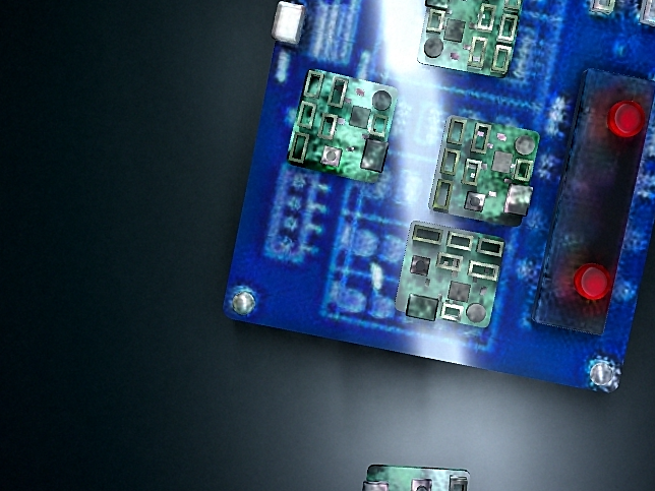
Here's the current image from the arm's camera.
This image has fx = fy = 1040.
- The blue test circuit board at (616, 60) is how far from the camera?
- approx. 10.0 in
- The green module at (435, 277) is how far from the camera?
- approx. 10.1 in
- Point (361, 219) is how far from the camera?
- approx. 10.2 in
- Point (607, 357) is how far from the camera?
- approx. 10.2 in
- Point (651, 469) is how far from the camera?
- approx. 10.9 in
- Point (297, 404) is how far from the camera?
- approx. 11.0 in
